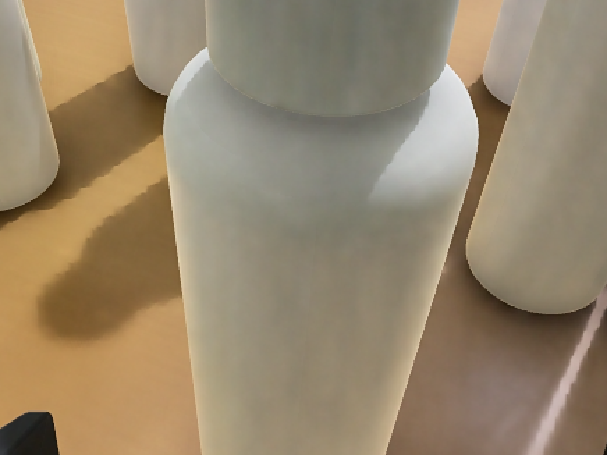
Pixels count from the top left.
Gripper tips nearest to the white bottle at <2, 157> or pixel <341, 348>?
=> My pick is pixel <341, 348>.
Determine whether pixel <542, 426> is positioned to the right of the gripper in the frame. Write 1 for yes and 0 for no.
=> 1
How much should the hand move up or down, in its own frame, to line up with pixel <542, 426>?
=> Shift 52 millimeters down.
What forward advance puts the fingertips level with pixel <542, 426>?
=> Close to 65 millimeters.
